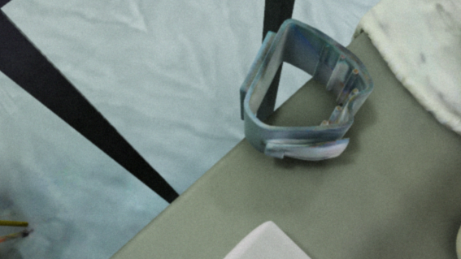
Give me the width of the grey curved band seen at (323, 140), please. 4.2 centimeters
